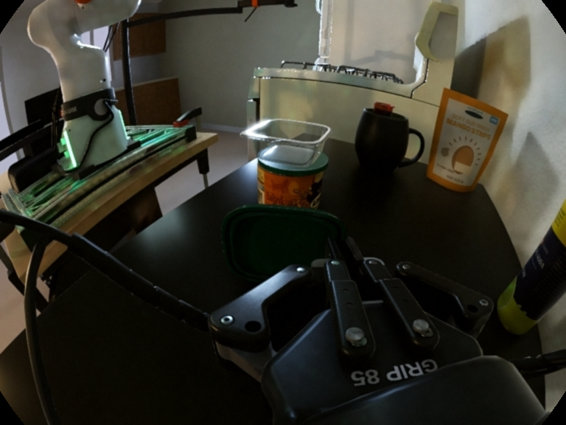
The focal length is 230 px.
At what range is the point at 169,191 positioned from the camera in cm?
176.2

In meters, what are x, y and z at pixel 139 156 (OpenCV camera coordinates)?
(-0.309, -0.122, 0.421)

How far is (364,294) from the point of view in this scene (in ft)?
0.382

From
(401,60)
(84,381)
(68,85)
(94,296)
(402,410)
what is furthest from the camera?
(401,60)

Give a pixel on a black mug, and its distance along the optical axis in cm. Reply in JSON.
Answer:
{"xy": [375, 148], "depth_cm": 37.1}

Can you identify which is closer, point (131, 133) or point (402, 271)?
point (402, 271)

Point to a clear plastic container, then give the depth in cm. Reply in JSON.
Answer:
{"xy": [273, 138], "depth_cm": 22.7}

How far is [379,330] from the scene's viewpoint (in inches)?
2.82

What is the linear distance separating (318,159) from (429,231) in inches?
7.05

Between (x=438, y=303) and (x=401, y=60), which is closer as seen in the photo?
(x=438, y=303)

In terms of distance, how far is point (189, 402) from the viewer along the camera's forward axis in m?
0.110

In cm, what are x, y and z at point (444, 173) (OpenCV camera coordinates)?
(32.2, -7.7, 37.7)

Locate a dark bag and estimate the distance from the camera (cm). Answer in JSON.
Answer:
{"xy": [33, 173], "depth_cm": 31.6}

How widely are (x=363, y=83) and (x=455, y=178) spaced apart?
372 millimetres

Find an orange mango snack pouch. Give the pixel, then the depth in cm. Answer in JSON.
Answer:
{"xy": [455, 157], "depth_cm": 35.3}

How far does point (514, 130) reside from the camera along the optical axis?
10.78 inches

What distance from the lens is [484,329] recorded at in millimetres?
144

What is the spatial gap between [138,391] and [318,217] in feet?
0.601

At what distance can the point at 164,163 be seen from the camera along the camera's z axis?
0.461 m

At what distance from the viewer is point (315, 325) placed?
3.05 inches

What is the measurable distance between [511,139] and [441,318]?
18.68 inches
